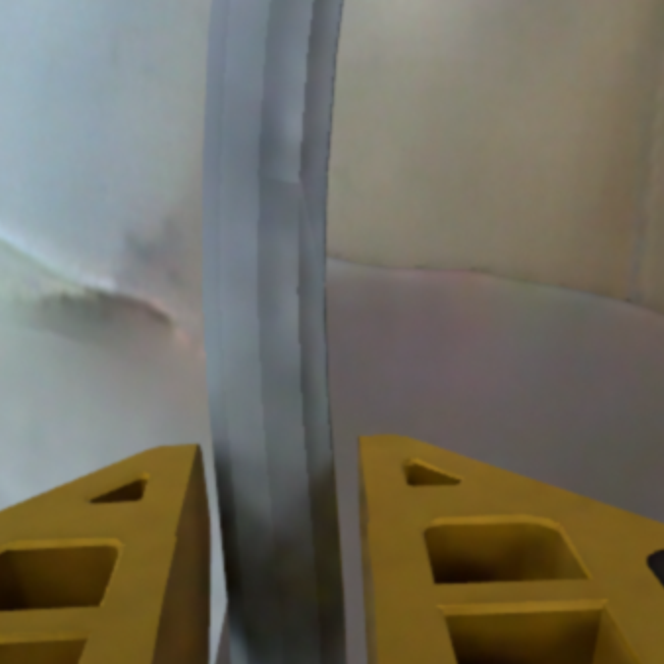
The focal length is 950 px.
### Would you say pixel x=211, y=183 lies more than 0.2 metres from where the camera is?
no

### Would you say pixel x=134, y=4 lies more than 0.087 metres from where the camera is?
yes

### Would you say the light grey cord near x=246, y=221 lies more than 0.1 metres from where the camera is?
no

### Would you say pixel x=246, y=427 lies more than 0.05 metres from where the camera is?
yes

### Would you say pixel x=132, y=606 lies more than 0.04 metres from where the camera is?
yes

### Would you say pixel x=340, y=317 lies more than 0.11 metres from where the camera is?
yes

